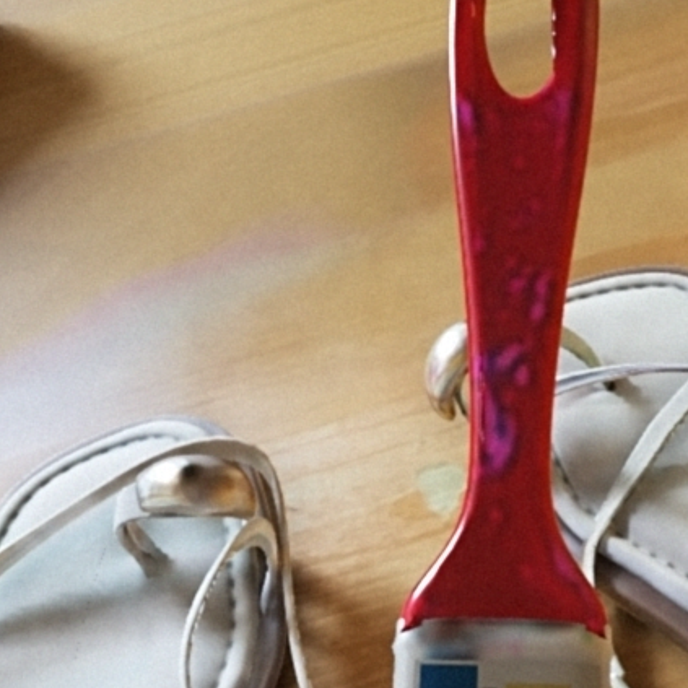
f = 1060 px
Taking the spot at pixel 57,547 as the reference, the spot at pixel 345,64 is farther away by 14.0 cm.
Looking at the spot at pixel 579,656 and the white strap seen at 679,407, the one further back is the white strap seen at 679,407.
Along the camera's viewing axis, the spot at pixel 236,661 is 26.3 cm out.
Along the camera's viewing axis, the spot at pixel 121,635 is 27.7 cm out.
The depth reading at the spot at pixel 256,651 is 26.8 cm.
